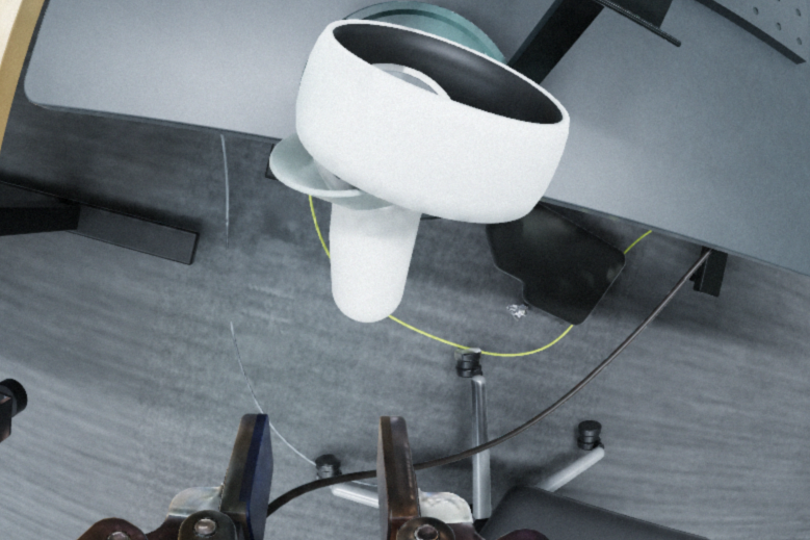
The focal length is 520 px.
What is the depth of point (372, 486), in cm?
105.5
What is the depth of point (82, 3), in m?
0.244
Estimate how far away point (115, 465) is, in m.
1.032
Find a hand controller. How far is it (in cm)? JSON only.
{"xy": [379, 87], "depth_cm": 12.0}
